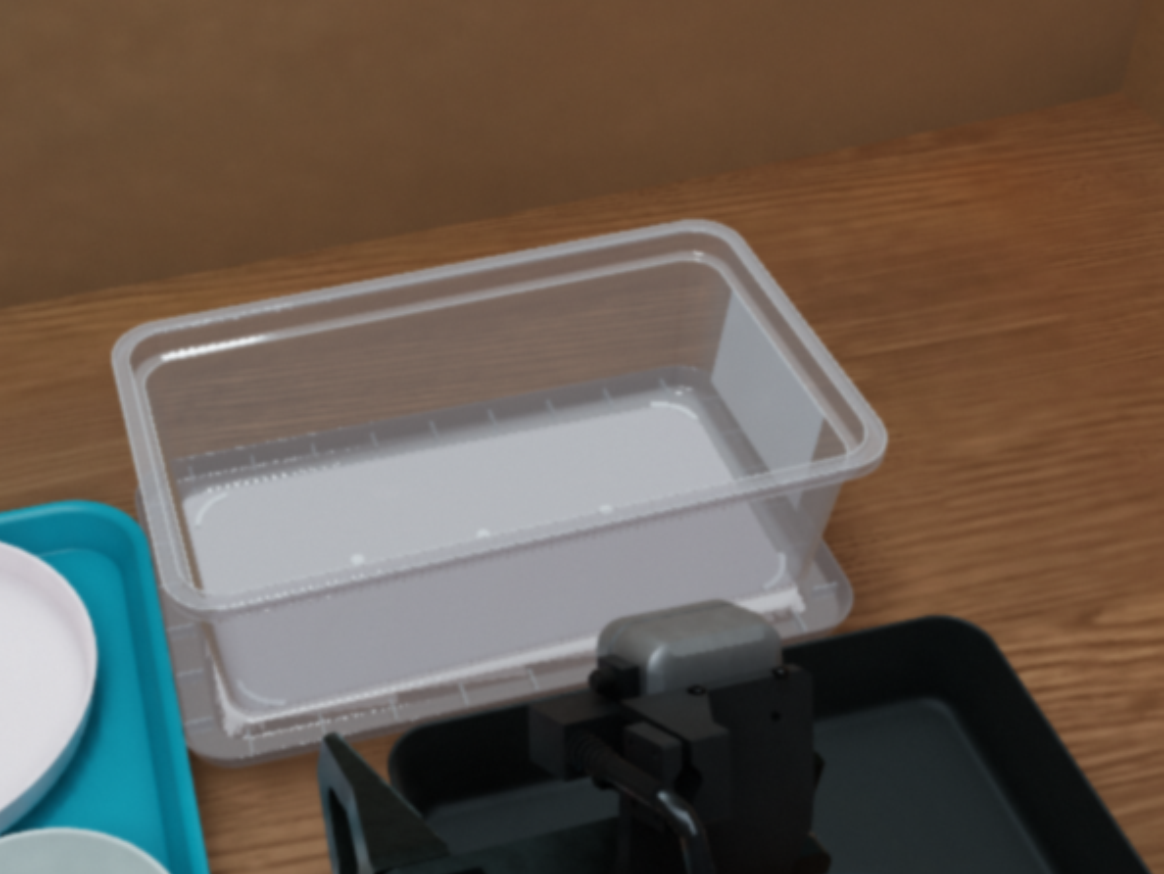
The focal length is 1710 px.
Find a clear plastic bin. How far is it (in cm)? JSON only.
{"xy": [439, 459], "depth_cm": 86.5}
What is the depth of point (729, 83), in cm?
104.8
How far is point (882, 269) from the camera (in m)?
1.002
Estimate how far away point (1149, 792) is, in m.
0.711
